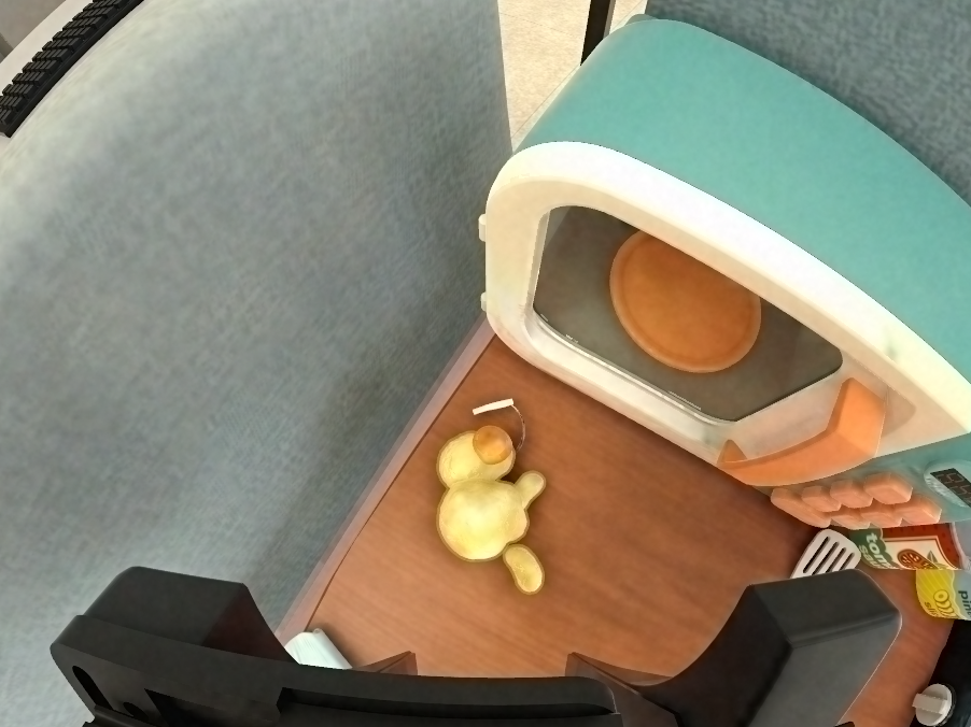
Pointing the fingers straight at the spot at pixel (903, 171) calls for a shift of 136 mm to the right and 166 mm up.
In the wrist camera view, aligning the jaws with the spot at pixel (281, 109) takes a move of 63 mm to the left and 170 mm up.
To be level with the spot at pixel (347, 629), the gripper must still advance 58 mm.
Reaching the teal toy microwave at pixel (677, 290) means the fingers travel 56 mm to the right, 114 mm up and 40 mm forward.
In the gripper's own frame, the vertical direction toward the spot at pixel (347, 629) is down.
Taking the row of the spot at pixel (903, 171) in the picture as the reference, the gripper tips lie below it.
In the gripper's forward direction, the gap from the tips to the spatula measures 66 mm.
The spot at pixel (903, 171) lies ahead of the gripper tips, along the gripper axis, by 24 mm.
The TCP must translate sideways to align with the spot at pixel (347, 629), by 70 mm to the left.
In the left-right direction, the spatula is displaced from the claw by 185 mm to the right.
